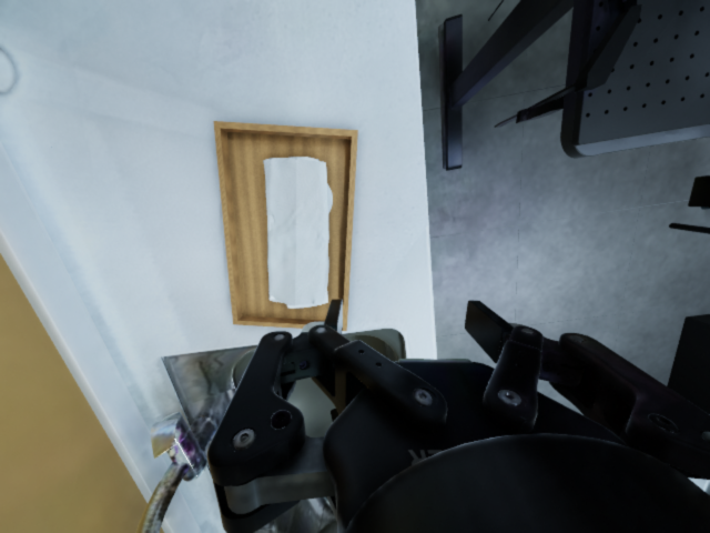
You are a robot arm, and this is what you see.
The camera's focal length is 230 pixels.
offset from gripper axis to the wooden tray at x=350, y=237: left 4.1cm; up 2.1cm
delta to the white serviette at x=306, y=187 (gripper frame): left 10.0cm; up 9.1cm; forward 18.4cm
lateral move to align with point x=331, y=113: left 6.7cm
the wooden tray at x=350, y=237 distance along gripper axis: 18.9cm
offset to point x=253, y=238, gripper frame: left 19.3cm; up 1.6cm; forward 20.7cm
